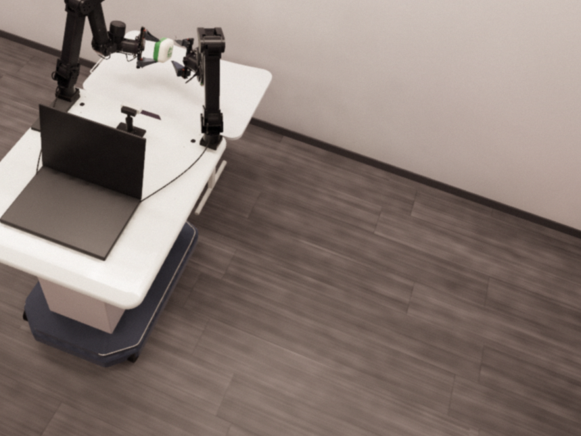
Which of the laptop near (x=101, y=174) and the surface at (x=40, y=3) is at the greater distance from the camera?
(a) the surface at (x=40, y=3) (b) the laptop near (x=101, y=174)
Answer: (a)
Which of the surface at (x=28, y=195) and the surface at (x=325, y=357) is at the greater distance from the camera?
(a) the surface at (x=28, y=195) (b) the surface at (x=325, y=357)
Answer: (b)
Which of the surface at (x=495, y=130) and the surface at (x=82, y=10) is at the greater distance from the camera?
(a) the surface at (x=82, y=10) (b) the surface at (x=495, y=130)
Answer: (b)
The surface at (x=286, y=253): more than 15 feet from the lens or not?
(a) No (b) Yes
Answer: (a)
